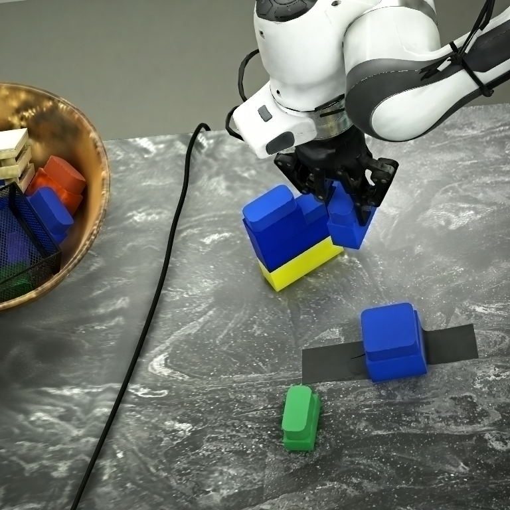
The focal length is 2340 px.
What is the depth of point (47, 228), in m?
2.844
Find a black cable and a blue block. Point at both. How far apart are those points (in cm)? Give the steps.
Black cable: at (137, 350), depth ≈ 275.6 cm
Blue block: at (386, 350), depth ≈ 260.5 cm
Offset across the image ≈ 28.1 cm
Depth offset = 275.6 − 260.5 = 15.1 cm
Straight-line distance = √(offset across the image² + depth offset²) = √(28.1² + 15.1²) = 31.9 cm
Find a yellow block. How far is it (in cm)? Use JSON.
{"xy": [297, 265], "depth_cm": 275.1}
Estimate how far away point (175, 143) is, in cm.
294.2
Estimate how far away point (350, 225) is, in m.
2.542
